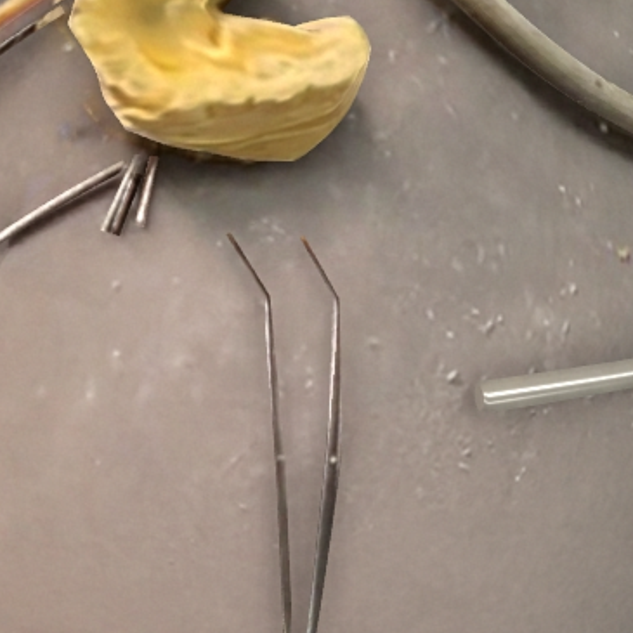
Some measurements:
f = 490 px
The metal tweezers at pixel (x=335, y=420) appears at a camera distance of 10.6 centimetres.
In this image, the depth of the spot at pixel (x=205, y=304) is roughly 10.8 centimetres.
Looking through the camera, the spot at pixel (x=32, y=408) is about 10.6 centimetres away.
